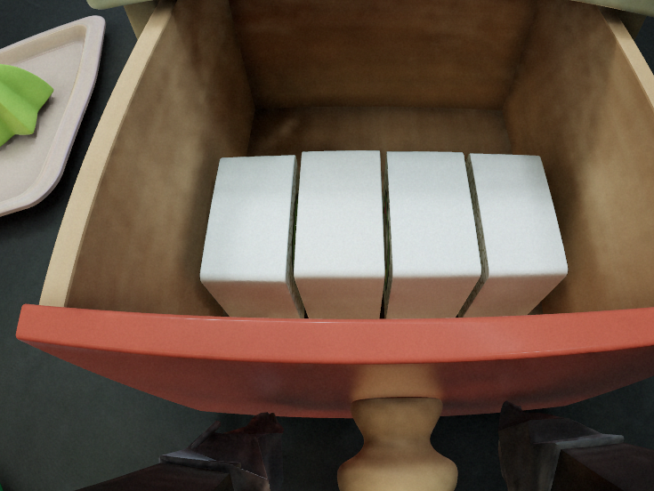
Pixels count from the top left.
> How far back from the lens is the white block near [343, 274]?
Approximately 104 millimetres.
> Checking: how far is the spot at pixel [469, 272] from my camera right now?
Approximately 101 millimetres.
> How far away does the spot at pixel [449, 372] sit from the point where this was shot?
Somewhere near 56 millimetres.
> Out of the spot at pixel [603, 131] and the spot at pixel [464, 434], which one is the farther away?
The more distant is the spot at pixel [464, 434].
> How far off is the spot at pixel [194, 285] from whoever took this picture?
About 116 millimetres.
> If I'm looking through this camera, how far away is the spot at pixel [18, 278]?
It's roughly 169 millimetres from the lens.
